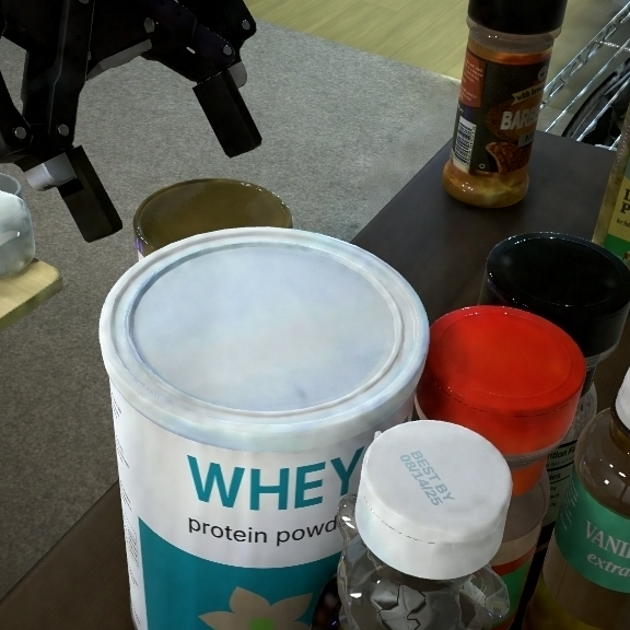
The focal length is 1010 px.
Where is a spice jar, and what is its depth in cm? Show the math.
Position in the image: (494, 88)
Edge pixels: (457, 107), (538, 119)
Span in pixels = √((538 − 457)² + (119 − 107)²) = 82 px
Real span ≈ 4.9 cm
Distance from the camera = focal length × real span ÷ span in pixels = 1010 × 4.9 ÷ 82 = 60.4 cm
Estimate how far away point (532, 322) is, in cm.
33.6
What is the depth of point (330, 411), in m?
0.29
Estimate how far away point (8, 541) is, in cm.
171.4
